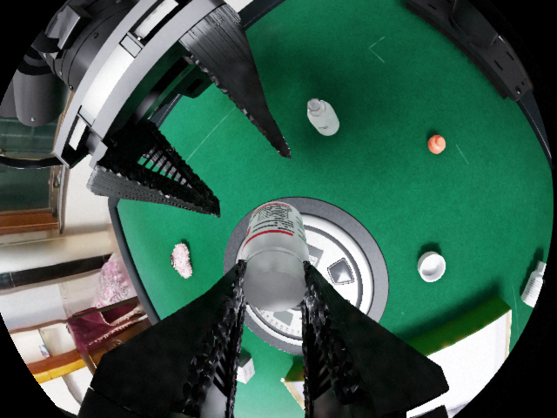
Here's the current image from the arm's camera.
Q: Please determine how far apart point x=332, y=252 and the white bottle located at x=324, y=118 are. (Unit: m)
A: 0.145
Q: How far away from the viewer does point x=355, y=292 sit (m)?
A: 0.215
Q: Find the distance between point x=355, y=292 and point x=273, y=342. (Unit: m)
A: 0.155
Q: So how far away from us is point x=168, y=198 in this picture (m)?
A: 0.094
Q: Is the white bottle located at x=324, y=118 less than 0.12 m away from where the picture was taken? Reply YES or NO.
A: NO
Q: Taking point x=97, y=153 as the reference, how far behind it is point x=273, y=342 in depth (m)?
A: 0.196
